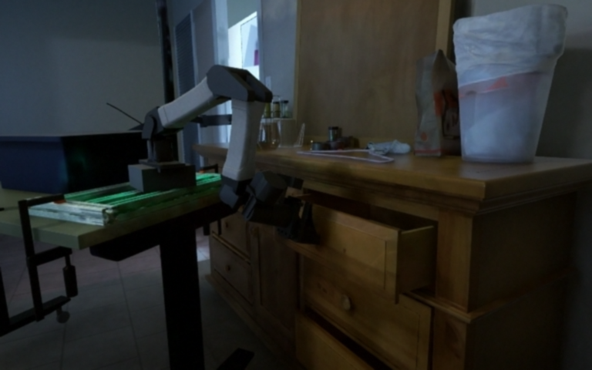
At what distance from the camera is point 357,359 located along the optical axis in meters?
0.997

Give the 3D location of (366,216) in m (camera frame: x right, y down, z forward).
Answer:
(0.260, 0.118, 1.351)

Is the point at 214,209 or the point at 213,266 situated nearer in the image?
the point at 214,209

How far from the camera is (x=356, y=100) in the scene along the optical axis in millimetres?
1477

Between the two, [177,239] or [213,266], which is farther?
[213,266]

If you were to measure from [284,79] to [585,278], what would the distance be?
5.517ft

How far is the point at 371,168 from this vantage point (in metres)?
0.858

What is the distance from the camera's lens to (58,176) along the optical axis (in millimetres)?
1092

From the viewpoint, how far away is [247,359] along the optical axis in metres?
1.342

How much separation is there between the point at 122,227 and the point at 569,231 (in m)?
1.085

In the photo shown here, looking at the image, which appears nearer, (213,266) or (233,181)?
(233,181)

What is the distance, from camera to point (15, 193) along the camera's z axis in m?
1.167

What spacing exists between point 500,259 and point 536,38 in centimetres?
46.3

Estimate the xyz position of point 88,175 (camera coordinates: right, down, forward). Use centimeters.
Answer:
(-64.0, -3.0, 113.0)

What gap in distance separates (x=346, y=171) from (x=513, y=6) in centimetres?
68.1

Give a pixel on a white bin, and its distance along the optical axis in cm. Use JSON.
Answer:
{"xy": [516, 72], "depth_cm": 79.4}

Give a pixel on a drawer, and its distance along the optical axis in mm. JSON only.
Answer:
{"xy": [237, 267], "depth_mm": 1796}

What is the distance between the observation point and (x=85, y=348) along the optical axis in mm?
1645

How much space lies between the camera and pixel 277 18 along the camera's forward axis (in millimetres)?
2146

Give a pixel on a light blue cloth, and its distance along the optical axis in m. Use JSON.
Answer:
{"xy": [394, 147], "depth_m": 1.153}
